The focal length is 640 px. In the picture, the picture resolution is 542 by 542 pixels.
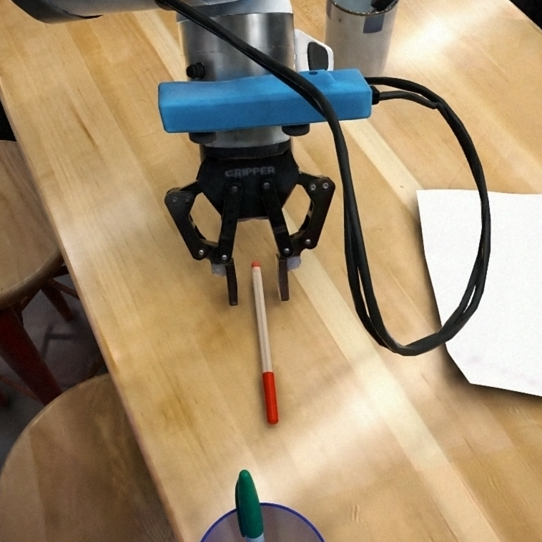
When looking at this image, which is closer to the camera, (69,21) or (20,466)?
(69,21)

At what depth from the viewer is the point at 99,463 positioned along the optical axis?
80.4 cm

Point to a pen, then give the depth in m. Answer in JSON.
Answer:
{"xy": [261, 305], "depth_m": 0.551}

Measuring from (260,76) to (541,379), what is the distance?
32.4 centimetres

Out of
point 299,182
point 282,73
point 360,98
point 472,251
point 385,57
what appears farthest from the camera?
point 385,57

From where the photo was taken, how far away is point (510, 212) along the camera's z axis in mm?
607

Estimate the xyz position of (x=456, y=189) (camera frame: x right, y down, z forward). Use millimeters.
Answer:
(175, -77, 607)

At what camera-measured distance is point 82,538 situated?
0.758 metres

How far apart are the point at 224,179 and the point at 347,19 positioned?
23.8cm

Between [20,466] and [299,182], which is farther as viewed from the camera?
[20,466]

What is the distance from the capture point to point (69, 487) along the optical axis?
78.9cm

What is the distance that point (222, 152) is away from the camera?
480 millimetres

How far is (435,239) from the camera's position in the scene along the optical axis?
1.920 ft

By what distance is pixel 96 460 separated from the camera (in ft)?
2.644

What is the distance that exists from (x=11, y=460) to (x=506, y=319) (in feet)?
2.027

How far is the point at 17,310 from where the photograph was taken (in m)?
1.142

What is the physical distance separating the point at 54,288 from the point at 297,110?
1212mm

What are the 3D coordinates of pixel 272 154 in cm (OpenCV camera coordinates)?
(0.1, -8.8, 48.5)
